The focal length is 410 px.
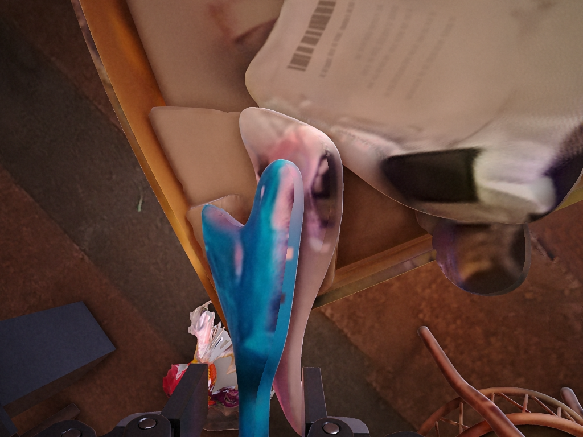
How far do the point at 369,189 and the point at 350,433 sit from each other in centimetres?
15.0

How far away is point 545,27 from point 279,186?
12.5 cm

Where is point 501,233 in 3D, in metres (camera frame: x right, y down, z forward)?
(0.088, 0.006, 0.172)

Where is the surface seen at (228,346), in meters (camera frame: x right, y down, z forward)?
(-0.121, 0.245, 0.785)

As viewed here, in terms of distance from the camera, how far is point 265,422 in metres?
0.154

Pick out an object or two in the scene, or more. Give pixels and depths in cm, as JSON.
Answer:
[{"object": "rounded brown container", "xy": [485, 269], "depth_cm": 17.3}, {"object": "rattan table", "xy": [526, 421], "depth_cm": 54.2}]

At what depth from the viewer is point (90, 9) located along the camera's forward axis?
0.691ft

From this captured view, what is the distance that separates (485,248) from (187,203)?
14.8 centimetres

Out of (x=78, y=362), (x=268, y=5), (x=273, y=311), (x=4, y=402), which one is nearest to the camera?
(x=273, y=311)

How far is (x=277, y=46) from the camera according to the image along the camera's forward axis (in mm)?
220

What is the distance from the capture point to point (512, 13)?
16.9cm

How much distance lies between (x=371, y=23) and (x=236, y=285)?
0.455ft

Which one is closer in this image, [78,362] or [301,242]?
[301,242]

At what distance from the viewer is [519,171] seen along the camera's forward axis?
0.519 ft

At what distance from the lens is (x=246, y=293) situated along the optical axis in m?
0.161

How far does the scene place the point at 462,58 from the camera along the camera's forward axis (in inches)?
7.02

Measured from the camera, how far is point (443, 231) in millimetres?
184

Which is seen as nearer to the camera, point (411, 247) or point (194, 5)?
point (411, 247)
